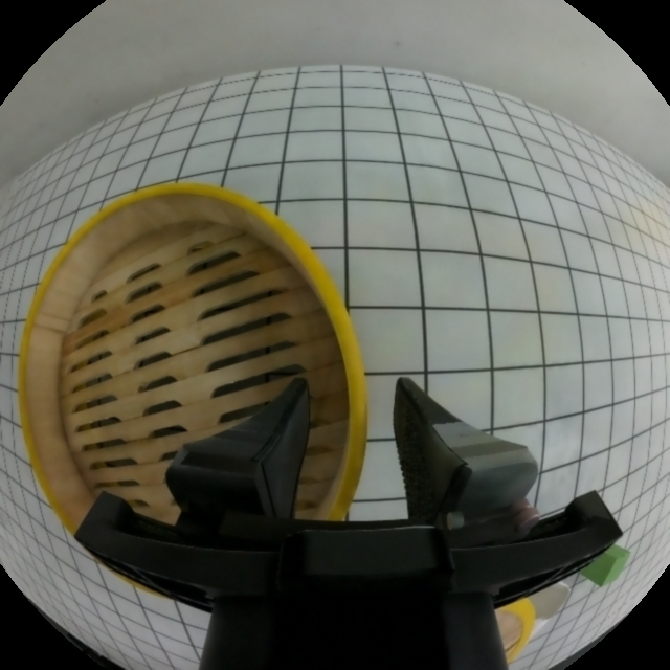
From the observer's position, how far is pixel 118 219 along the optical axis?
0.120m

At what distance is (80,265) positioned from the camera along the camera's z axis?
0.125 meters

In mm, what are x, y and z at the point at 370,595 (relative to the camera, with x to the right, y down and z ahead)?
(4, 32, 24)

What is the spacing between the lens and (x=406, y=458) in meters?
0.089

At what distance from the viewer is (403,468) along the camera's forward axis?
0.299ft

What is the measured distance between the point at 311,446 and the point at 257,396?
0.120 feet

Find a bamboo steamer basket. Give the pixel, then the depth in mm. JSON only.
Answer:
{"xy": [322, 340], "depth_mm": 137}

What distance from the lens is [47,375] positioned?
0.397 feet

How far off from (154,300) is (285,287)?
0.266 ft

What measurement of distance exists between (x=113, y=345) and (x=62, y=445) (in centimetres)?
9.1

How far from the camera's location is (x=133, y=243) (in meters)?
0.147

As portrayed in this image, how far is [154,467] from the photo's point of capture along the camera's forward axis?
0.126 m

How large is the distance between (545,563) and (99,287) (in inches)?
9.60

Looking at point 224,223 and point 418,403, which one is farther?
point 224,223

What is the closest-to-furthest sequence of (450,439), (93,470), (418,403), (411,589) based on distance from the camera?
1. (411,589)
2. (450,439)
3. (418,403)
4. (93,470)

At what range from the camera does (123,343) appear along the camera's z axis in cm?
13.7

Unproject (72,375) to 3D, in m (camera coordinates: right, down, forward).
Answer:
(-0.185, 0.028, 0.134)

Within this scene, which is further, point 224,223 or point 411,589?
point 224,223
